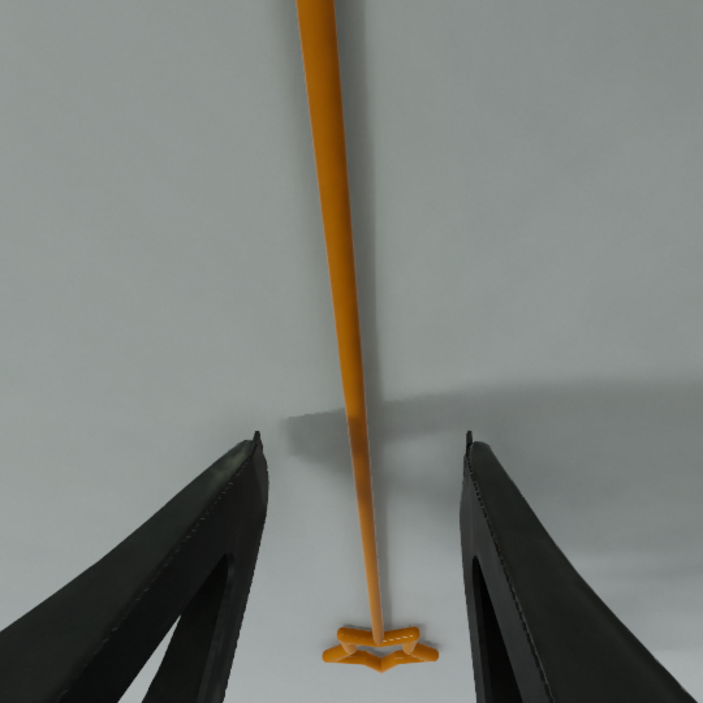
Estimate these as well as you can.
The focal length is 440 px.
In gripper coordinates, the offset from the fingertips to the spot at x=404, y=637 is 8 millimetres right, 117 millimetres down and 21 millimetres forward.
In gripper coordinates, the offset from the fingertips to the spot at x=345, y=655 is 15 millimetres left, 134 millimetres down and 22 millimetres forward.
